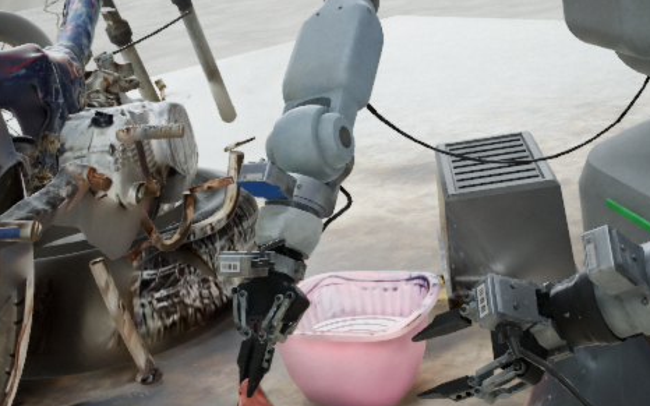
am i right that pixel 204,303 is further from camera than pixel 190,28
Reply YES or NO. Answer: NO
am i right that pixel 617,325 is further from camera than pixel 226,290
Reply YES or NO. Answer: NO
am i right that pixel 561,268 is further from camera than pixel 624,226
Reply YES or NO. Answer: YES
what is distance of pixel 34,87 to the camera Answer: about 1.52 meters
Give an estimate of the distance between pixel 226,290 and pixel 204,303. Answer: about 0.05 meters
Estimate how far pixel 190,28 lies from pixel 624,226 in the physical scene. Answer: about 1.15 meters
